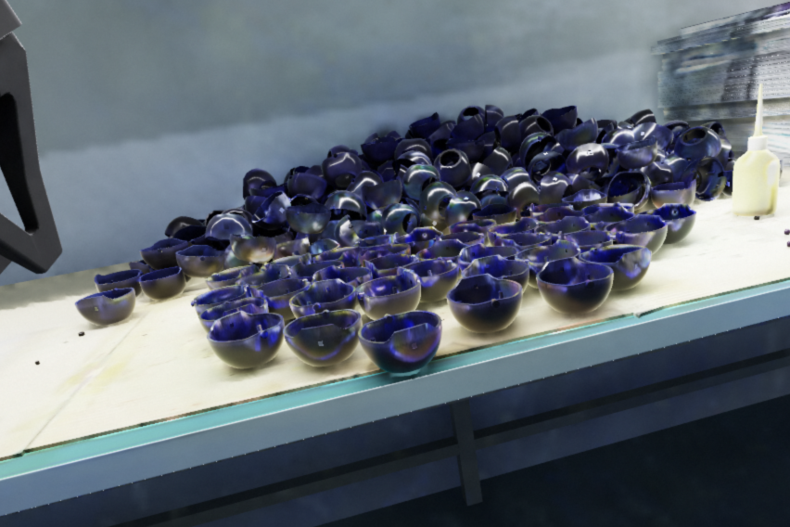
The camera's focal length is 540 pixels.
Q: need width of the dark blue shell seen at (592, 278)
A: Approx. 63 millimeters
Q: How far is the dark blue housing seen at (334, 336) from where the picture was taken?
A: Approx. 435 millimeters
